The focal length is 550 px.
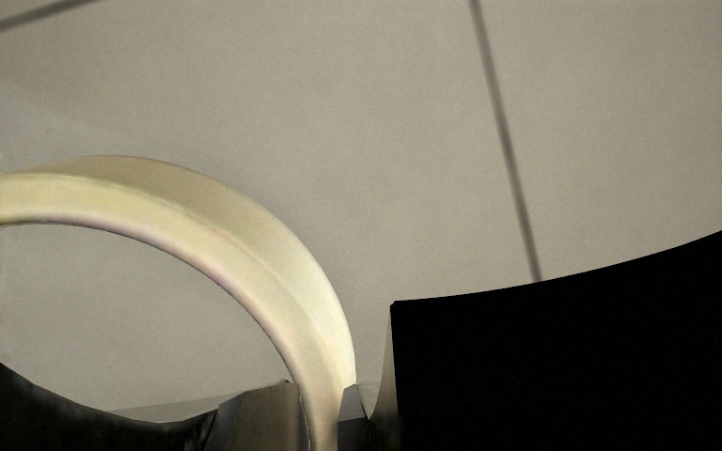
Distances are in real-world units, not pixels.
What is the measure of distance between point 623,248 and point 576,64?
0.182 ft

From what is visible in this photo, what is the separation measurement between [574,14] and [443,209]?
2.45 inches

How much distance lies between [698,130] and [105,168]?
152 mm

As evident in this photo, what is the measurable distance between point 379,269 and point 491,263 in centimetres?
3.3

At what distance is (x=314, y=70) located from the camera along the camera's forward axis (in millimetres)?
147

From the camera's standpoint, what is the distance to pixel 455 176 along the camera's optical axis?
0.510 ft

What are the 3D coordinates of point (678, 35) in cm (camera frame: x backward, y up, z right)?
(-14.7, 5.1, 8.5)

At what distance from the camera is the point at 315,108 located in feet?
0.49

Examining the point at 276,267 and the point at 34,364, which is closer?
the point at 276,267

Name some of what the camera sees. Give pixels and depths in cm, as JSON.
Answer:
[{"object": "cream masking tape roll", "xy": [288, 271], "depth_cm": 8.7}]

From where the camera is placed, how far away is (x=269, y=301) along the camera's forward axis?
8.3 centimetres

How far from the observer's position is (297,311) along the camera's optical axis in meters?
0.08

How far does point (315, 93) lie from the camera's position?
0.488 ft

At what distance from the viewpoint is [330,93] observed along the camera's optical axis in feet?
0.49

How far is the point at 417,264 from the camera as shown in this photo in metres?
0.16

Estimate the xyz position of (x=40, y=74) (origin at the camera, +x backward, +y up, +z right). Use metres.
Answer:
(-0.146, 0.040, -0.085)

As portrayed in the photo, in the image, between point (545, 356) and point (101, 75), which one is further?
point (101, 75)

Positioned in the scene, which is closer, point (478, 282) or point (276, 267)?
point (276, 267)
